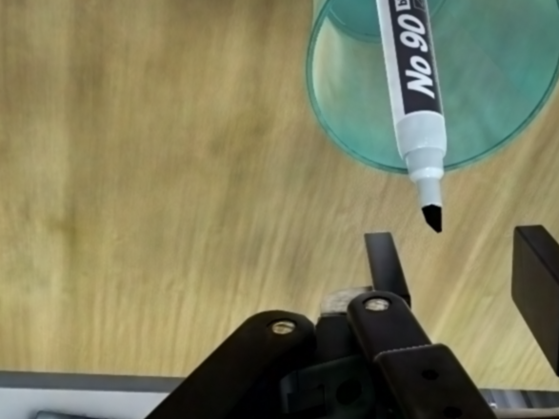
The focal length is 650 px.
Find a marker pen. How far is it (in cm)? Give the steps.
Pixel: (401, 48)
Endpoints: (389, 92), (438, 85)
Size in pixels = √((438 - 389)² + (92 - 85)²) = 49 px
Real size ≈ 1.6 cm
Distance = focal length · real size / size in pixels = 650 · 1.6 / 49 = 21.2 cm
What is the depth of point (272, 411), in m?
0.12
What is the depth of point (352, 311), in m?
0.12
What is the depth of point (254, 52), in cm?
26.8
